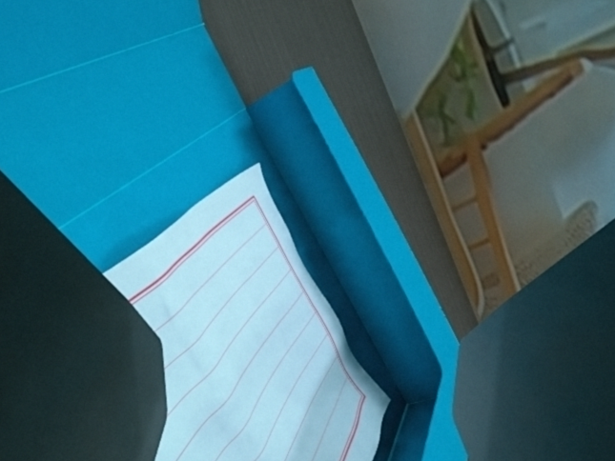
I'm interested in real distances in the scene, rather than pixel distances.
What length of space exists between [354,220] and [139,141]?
154 mm

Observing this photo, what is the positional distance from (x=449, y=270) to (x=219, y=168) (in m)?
0.344

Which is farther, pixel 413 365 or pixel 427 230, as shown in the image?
pixel 427 230

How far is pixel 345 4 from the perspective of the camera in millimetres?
616

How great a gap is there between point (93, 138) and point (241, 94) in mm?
142

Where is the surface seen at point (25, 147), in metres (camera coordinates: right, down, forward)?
(-0.110, -0.033, 0.242)

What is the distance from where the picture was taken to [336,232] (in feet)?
1.345

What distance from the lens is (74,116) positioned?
269 millimetres

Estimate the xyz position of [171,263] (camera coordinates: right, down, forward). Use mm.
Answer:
(-62, 15, 283)

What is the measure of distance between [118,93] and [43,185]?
7.2cm

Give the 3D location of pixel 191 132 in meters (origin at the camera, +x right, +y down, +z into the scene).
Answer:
(-0.063, -0.053, 0.338)

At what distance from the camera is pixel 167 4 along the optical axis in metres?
0.344

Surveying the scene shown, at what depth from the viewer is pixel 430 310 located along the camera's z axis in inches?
15.39

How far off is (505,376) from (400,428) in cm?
38.7

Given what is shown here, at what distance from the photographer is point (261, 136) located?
398 mm

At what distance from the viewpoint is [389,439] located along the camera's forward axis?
0.414 meters

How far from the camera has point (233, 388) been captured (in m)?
0.294

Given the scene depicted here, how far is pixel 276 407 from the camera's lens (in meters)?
0.320

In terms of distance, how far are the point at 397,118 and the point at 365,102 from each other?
7.0 centimetres

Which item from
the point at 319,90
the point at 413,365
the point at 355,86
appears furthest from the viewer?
the point at 355,86

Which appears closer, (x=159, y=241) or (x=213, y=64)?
(x=159, y=241)

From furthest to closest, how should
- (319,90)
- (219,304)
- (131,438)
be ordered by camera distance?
(319,90) > (219,304) > (131,438)

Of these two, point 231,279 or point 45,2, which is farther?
point 231,279
